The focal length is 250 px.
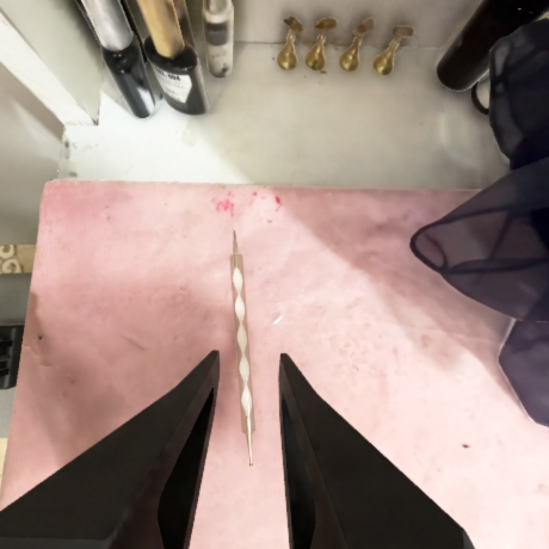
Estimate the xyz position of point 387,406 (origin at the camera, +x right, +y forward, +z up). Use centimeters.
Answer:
(6.3, 14.6, -7.4)

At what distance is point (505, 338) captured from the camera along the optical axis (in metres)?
0.157

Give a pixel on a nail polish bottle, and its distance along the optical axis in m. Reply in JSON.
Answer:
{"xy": [130, 72], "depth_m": 0.133}

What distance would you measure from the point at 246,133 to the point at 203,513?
0.225 m

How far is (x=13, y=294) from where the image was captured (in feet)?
2.310

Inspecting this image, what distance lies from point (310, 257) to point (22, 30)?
6.99 inches

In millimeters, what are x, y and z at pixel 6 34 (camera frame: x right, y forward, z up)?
(-121, 104, 109)

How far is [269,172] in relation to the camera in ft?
0.542

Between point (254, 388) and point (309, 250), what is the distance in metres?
0.087

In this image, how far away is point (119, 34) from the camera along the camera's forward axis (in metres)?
0.120

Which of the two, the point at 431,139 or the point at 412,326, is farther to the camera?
the point at 431,139

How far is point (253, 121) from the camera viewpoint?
6.68 inches

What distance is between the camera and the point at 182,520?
0.073m

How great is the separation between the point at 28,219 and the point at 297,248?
2.876ft

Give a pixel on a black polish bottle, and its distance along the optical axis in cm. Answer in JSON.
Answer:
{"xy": [180, 92], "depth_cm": 14.7}

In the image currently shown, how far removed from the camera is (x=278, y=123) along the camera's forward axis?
0.171 m

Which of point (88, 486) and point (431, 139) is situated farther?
point (431, 139)

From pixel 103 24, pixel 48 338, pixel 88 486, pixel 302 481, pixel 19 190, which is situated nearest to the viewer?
pixel 88 486

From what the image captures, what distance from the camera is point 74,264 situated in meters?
0.144
